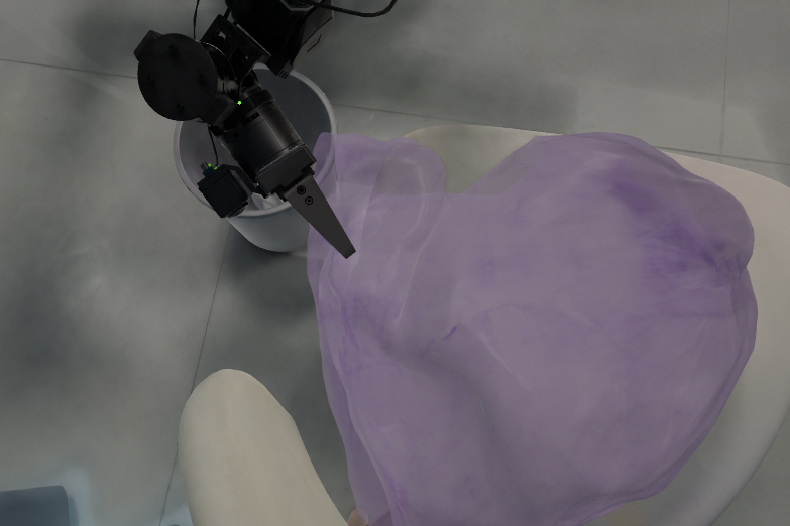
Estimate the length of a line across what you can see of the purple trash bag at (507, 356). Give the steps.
True span ≈ 33.1 cm
Edge pixels: (322, 356), (750, 356)
Apparent span = 750 - 322 = 428 px
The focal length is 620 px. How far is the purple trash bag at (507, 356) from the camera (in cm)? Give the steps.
Depth = focal length * true span / apparent span = 620 * 33.1 / 428 = 47.9 cm
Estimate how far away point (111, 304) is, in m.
1.055
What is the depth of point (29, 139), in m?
1.140
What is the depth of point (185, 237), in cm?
107.5
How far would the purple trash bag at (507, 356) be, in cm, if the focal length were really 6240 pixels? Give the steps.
Depth = focal length * true span / apparent span = 6240 * 33.1 / 428 = 482.6 cm
